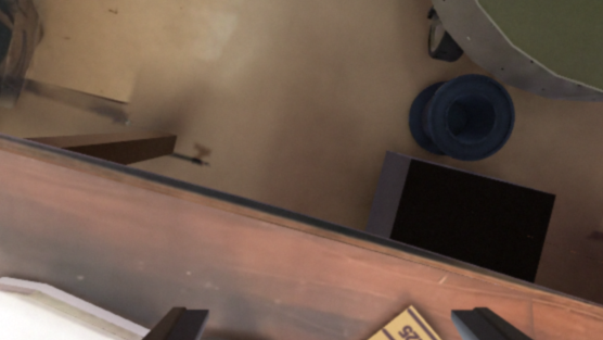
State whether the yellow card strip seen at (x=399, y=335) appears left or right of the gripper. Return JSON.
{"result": "right"}
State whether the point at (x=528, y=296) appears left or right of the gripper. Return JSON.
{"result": "right"}
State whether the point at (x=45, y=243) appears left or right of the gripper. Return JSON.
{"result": "left"}
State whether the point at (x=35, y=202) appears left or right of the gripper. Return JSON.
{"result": "left"}
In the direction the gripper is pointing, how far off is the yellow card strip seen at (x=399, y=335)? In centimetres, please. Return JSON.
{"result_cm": 10.9}
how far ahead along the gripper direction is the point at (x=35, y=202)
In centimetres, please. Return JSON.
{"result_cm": 11.6}
